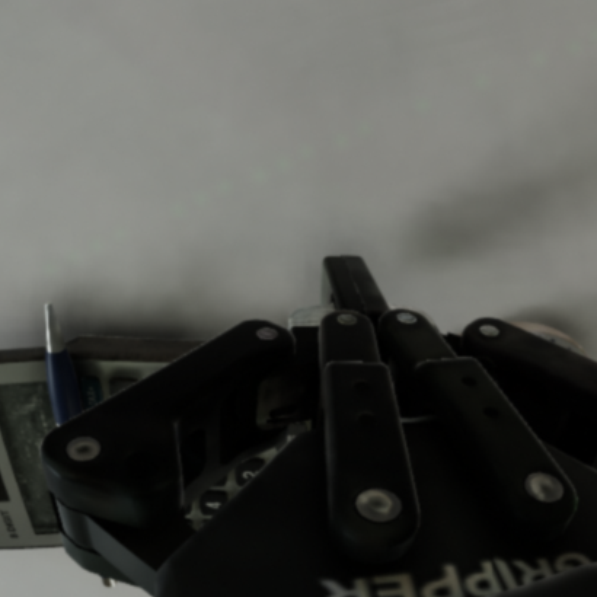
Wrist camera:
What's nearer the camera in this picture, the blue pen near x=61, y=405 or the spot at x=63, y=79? spot at x=63, y=79
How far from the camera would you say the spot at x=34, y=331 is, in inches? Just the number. 7.5
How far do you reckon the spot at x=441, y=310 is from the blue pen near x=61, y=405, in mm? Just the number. 131
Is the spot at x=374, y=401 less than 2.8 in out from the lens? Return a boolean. false
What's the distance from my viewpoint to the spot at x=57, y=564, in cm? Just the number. 25.8
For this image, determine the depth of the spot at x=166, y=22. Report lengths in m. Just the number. 0.144
